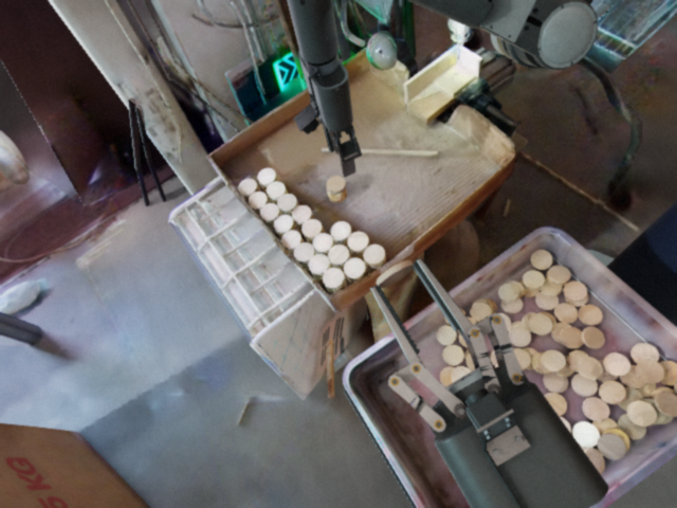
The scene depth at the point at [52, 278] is 1.544 m.
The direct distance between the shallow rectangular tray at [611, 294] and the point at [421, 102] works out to 0.484 m.
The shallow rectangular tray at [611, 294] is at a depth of 0.678 m.
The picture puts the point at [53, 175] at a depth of 1.761 m.
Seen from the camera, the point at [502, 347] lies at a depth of 0.327 m.
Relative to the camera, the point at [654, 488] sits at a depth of 1.078 m.
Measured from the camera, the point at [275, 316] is 0.754 m away.
